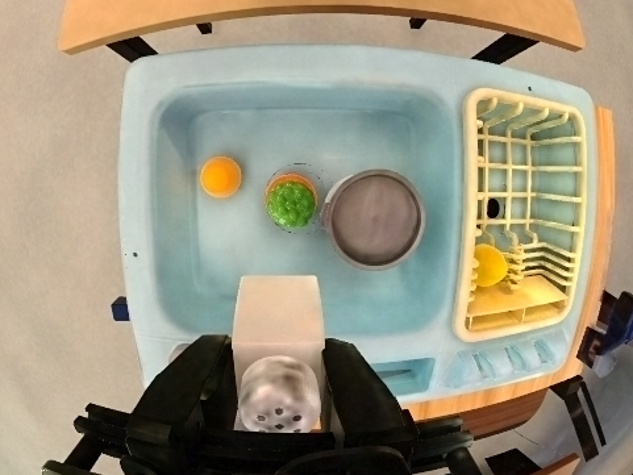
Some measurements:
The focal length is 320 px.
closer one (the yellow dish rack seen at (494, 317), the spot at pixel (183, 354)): the spot at pixel (183, 354)
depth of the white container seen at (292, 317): 10.8 cm
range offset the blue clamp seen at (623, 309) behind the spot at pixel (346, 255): 7.3 cm
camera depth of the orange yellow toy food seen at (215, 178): 20.5 cm
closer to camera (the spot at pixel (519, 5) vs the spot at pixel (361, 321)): the spot at pixel (361, 321)
